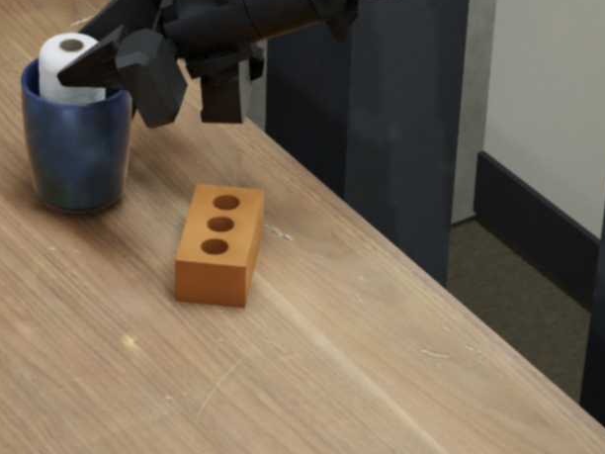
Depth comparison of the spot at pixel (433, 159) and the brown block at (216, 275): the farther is the spot at pixel (433, 159).
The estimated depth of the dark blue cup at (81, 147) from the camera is 1.73 metres.
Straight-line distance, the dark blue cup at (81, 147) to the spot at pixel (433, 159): 0.66 metres.
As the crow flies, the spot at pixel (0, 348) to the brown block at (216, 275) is 0.16 metres.
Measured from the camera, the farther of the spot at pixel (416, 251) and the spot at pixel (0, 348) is the spot at pixel (416, 251).
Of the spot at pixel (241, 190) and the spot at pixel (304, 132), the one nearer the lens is the spot at pixel (241, 190).
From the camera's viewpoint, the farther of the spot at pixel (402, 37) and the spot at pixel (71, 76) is the spot at pixel (402, 37).
